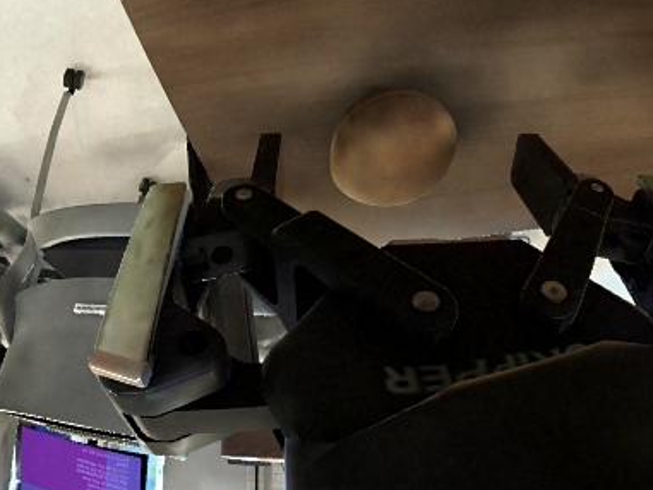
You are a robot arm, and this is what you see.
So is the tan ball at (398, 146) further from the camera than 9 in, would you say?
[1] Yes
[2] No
2

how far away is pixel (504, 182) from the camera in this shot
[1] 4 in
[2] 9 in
2

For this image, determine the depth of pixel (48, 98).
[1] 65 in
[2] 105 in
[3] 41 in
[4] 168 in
3

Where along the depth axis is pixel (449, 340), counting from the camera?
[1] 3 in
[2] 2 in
1

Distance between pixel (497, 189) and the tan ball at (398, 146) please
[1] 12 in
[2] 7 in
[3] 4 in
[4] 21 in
3

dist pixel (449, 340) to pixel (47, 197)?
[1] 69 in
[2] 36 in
1

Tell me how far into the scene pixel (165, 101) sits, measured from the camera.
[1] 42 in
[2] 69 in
1

